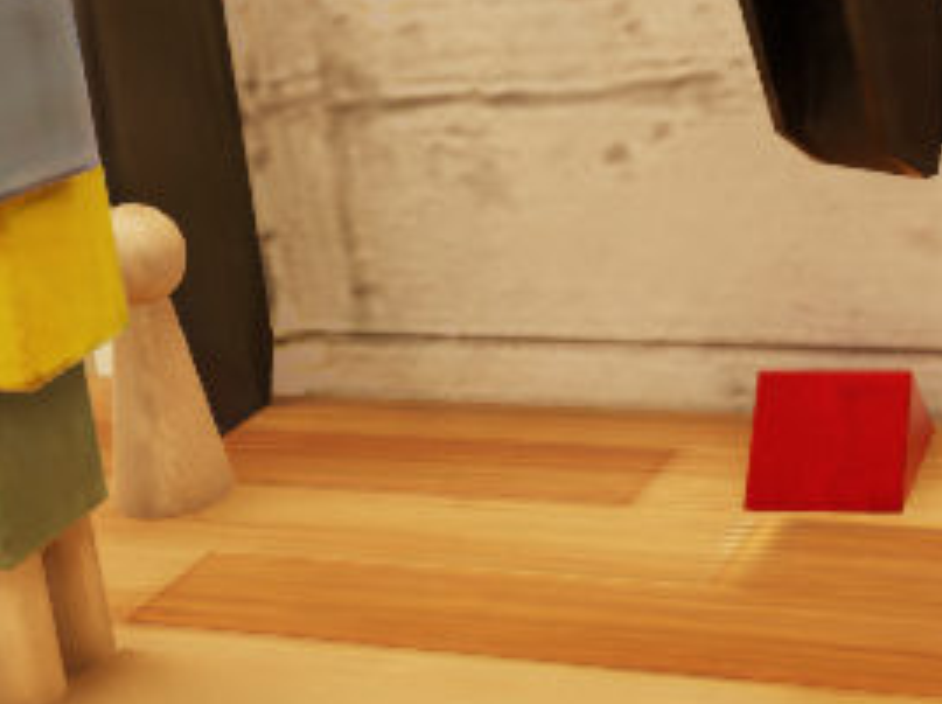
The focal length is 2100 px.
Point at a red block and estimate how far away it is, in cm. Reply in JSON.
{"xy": [859, 422], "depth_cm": 38.6}
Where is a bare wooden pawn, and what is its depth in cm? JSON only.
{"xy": [173, 429], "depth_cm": 40.9}
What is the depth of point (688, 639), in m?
0.338
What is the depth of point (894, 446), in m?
0.382
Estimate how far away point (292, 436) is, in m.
0.448
